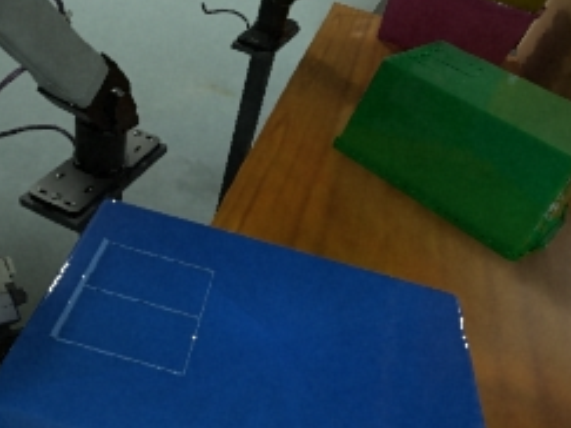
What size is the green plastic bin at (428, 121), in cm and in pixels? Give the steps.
Actual span ≈ 30.1 cm
Edge pixels: (373, 77), (570, 197)
Span in pixels = √((570 - 373)² + (197 - 77)²) = 231 px
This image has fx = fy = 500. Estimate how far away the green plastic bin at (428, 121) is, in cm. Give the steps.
Distance from the camera = focal length × actual span / span in pixels = 500 × 30.1 / 231 = 65.2 cm
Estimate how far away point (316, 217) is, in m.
0.657
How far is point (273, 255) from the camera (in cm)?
37.2
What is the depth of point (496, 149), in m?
0.636
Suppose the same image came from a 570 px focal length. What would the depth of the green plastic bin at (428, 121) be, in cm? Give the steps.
Distance from the camera = focal length × actual span / span in pixels = 570 × 30.1 / 231 = 74.3 cm
